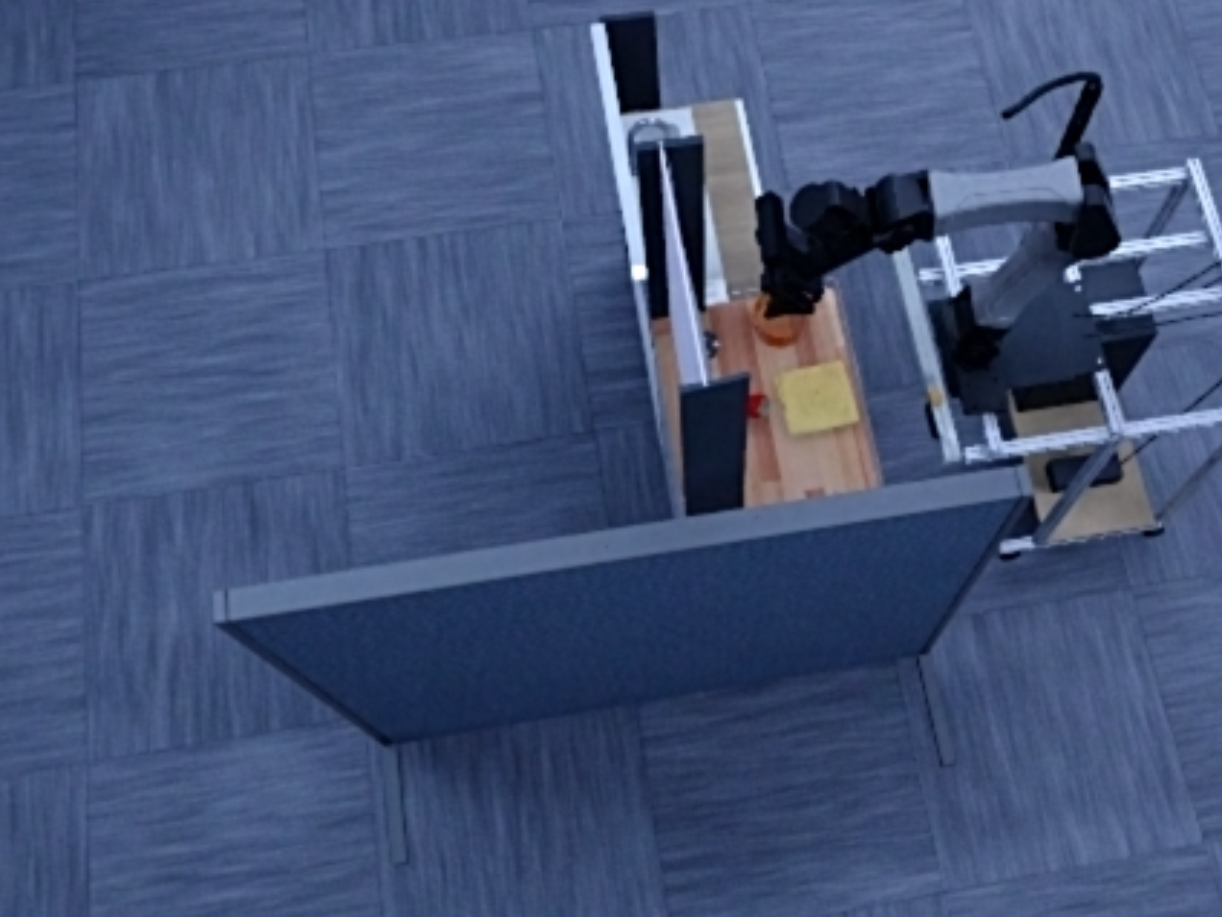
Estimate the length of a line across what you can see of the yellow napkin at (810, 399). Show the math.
Real size ≈ 10.9 cm
Edge pixels: (781, 407), (850, 390)
Size in pixels = √((850 − 781)² + (407 − 390)²) = 71 px
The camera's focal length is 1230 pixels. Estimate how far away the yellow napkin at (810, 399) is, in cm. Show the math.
Distance = focal length × real size ÷ size in pixels = 1230 × 10.9 ÷ 71 = 188.8 cm
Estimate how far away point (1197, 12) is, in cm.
290.0
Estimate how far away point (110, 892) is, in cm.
217.3
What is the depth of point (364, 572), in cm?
151.4
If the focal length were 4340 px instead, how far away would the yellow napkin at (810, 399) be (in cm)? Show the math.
Distance = focal length × real size ÷ size in pixels = 4340 × 10.9 ÷ 71 = 666.3 cm
